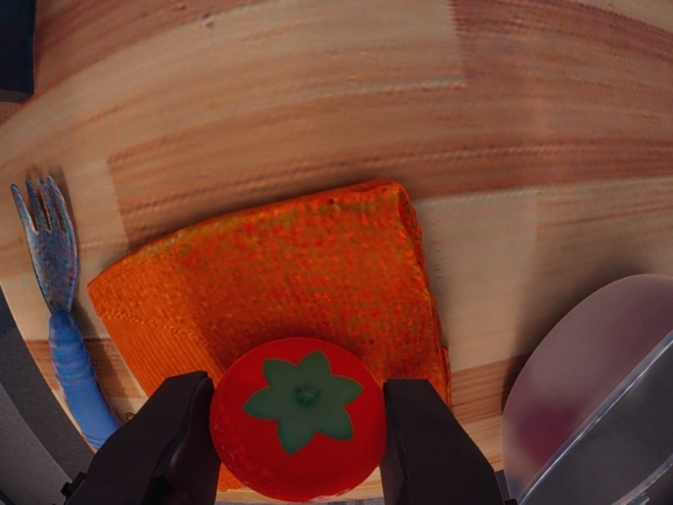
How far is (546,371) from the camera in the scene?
0.259 feet

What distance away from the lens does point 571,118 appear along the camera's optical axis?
0.075 metres

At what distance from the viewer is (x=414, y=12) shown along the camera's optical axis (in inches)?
2.64

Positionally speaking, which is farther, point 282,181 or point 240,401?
point 282,181

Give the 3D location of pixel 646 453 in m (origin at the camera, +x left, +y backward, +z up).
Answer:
(-0.146, -0.085, -0.095)

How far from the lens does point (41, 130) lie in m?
0.073

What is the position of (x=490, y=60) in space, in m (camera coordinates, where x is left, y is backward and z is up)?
(-0.041, -0.071, 0.051)

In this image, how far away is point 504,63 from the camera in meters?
0.071

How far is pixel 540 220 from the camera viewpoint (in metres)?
0.085

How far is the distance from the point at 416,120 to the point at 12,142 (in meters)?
0.138

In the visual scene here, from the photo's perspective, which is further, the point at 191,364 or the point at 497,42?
the point at 191,364

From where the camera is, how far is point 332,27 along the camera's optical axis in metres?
0.069

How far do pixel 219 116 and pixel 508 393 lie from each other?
13.3 centimetres

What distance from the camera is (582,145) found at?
0.077 m

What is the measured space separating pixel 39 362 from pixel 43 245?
0.068m

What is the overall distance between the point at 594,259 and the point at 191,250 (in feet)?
0.410

